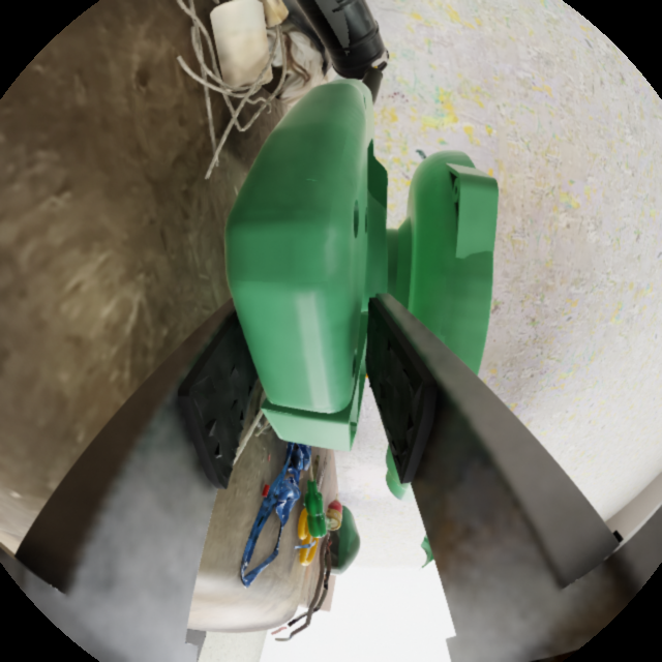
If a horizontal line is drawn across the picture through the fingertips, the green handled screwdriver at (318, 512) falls below it.
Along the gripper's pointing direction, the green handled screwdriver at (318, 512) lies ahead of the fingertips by 9 cm.
